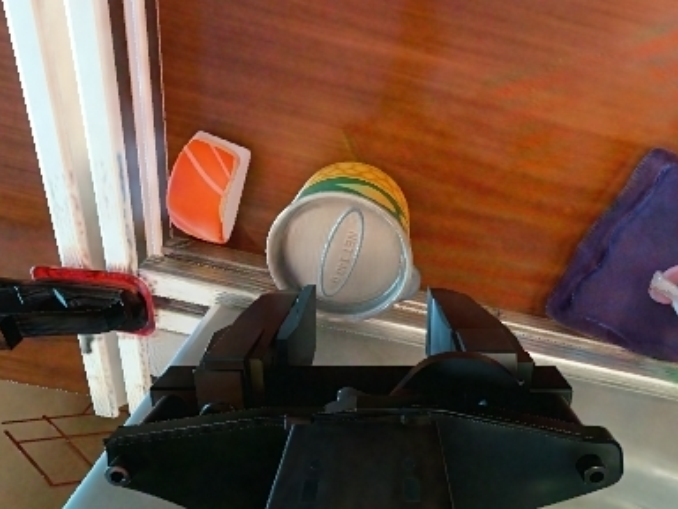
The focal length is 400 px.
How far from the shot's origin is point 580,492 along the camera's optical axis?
7.4 cm

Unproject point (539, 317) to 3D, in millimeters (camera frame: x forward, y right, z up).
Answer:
(240, 128, -40)

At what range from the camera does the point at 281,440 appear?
0.255 feet

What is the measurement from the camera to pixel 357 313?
0.19 metres

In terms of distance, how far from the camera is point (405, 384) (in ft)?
0.27

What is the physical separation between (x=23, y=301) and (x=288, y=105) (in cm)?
16.2

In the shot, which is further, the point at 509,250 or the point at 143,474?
the point at 509,250

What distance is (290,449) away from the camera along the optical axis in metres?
0.07

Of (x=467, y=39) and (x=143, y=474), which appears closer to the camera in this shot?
(x=143, y=474)

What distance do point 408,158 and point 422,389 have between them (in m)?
0.15

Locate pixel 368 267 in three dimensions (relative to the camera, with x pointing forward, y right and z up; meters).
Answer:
(0.188, 0.015, -0.006)

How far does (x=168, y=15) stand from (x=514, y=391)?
0.689ft

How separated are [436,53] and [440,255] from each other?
0.350ft

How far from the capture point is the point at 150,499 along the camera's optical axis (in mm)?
132

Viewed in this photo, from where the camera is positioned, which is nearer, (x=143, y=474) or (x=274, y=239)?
(x=143, y=474)

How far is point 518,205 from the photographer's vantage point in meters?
0.21

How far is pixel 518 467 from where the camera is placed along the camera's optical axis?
7.4 cm
